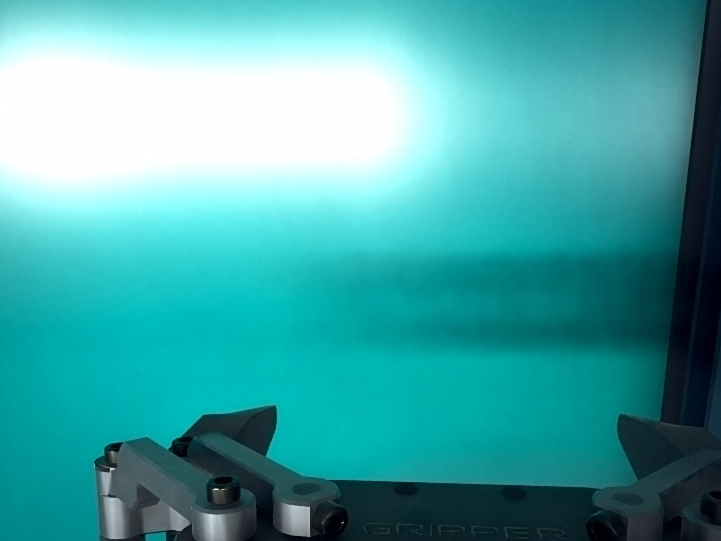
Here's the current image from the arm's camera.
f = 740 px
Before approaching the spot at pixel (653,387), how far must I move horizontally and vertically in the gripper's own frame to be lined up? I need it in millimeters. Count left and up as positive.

-100, -24

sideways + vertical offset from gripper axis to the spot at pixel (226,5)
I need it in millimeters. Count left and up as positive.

85, 137

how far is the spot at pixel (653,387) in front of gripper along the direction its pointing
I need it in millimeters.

111

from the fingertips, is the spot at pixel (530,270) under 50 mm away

nope

